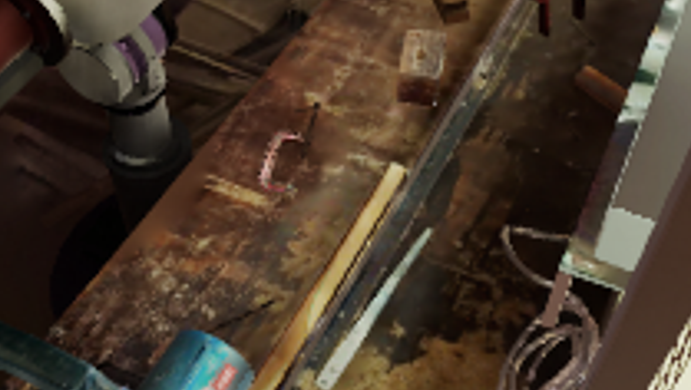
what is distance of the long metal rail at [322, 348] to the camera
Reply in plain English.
1.20 m.
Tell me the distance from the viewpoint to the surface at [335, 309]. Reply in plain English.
That's 1.23 m.
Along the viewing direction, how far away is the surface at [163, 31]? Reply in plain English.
Maybe 1.46 m.
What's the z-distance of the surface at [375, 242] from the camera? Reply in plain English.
Somewhere near 1.30 m.
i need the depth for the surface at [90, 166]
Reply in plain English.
Approximately 2.51 m.
